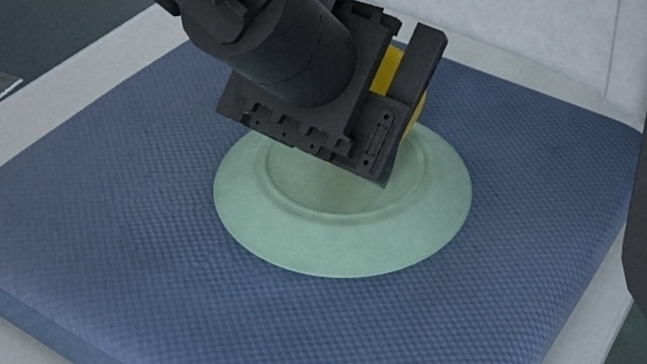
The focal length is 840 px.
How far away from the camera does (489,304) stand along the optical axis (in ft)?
1.845

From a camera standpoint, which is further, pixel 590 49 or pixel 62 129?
pixel 62 129

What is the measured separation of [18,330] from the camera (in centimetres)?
61.7

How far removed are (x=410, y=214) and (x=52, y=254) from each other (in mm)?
255

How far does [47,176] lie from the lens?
66.9cm

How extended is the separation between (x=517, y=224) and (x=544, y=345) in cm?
10.2

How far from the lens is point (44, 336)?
1.913 feet

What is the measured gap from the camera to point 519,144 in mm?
693

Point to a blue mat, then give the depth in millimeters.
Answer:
(131,217), 633 millimeters

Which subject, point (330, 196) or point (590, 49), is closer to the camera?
point (590, 49)

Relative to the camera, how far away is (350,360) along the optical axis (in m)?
0.529

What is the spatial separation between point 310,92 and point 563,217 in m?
0.253

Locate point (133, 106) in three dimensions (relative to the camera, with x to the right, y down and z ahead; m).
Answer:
(-0.161, -0.063, 0.737)

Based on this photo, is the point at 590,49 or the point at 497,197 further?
the point at 497,197

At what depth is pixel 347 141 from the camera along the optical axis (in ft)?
1.627

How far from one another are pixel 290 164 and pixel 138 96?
0.597 feet

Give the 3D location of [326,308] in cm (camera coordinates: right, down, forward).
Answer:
(0.2, 8.6, 56.2)

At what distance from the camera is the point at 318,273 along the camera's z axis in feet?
1.916
